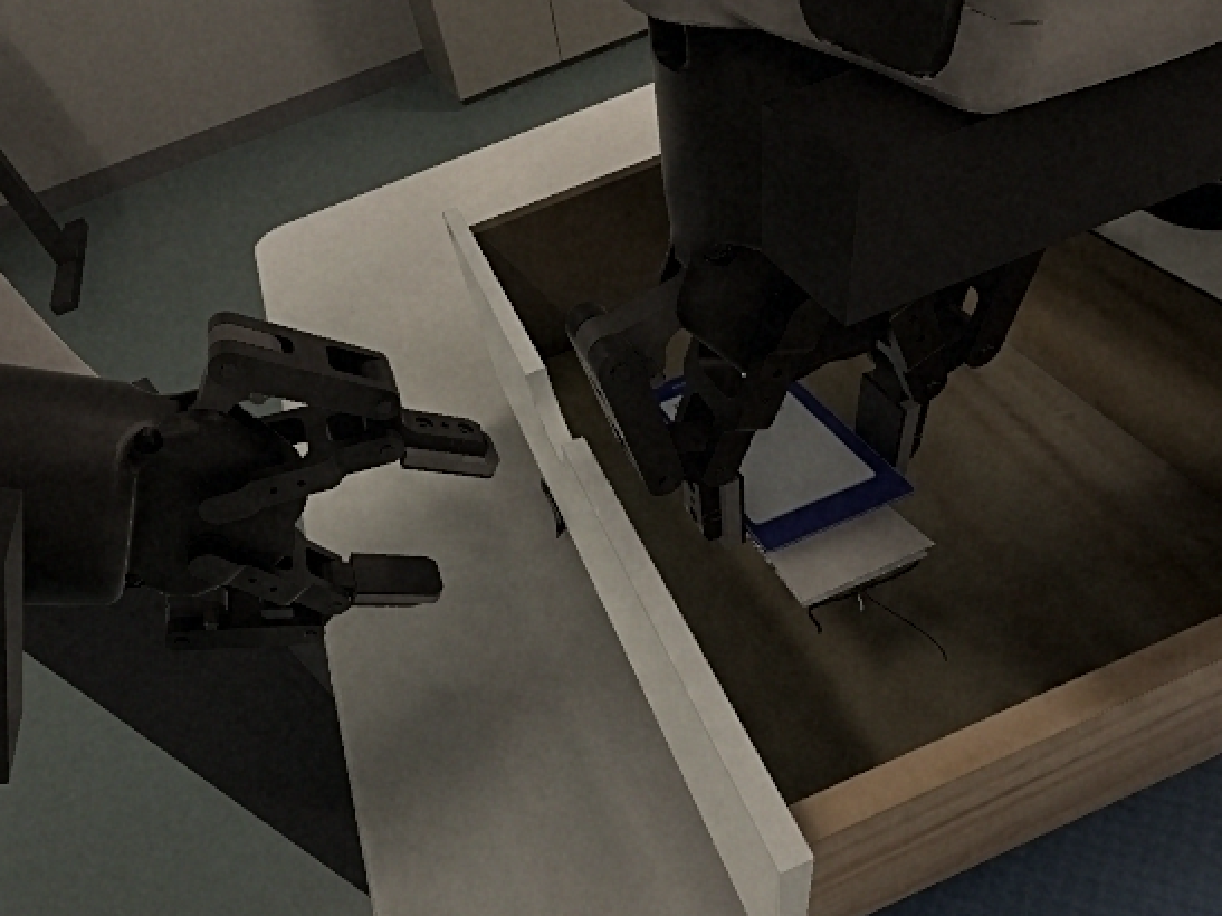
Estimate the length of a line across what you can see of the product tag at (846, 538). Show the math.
True size ≈ 5.6 cm
Edge pixels: (784, 584), (915, 487)
Size in the image = √((915 − 784)² + (584 − 487)²) = 163 px
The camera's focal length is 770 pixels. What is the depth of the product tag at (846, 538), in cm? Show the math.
Depth = focal length × true size ÷ size in the image = 770 × 5.6 ÷ 163 = 26.5 cm
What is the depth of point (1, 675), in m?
0.191
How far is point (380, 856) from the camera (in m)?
0.326
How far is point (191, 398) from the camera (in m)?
0.247
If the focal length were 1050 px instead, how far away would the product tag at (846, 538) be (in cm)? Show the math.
Depth = focal length × true size ÷ size in the image = 1050 × 5.6 ÷ 163 = 36.1 cm
